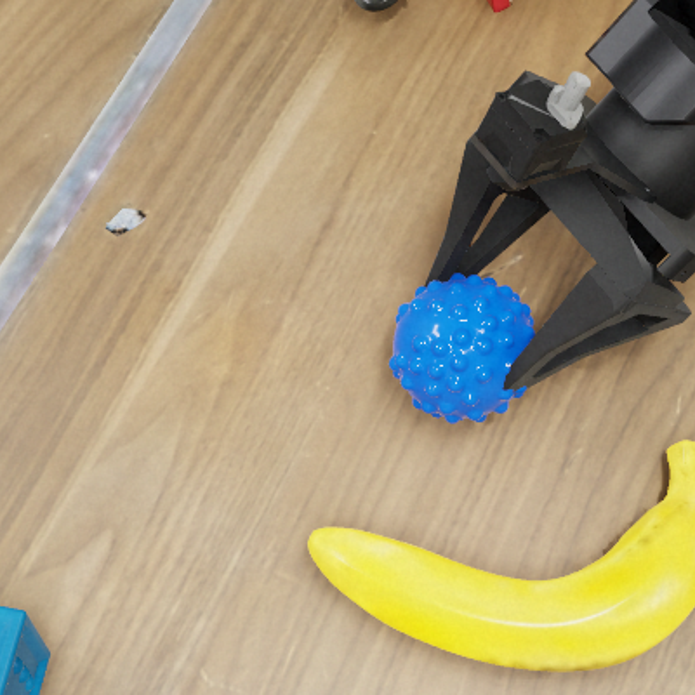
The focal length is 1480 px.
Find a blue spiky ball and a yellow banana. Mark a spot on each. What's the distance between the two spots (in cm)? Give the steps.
Blue spiky ball: pixel (483, 329), depth: about 58.7 cm
Yellow banana: pixel (647, 563), depth: about 57.4 cm
Gap in the image plane: about 11.0 cm
Depth gap = 58.7 - 57.4 = 1.3 cm
Distance = sqrt(gap in the image plane^2 + depth gap^2) = sqrt(11.0^2 + 1.3^2) = 11.1 cm
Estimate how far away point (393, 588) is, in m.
0.578
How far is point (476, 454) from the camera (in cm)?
64.0
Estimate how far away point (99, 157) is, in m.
0.721
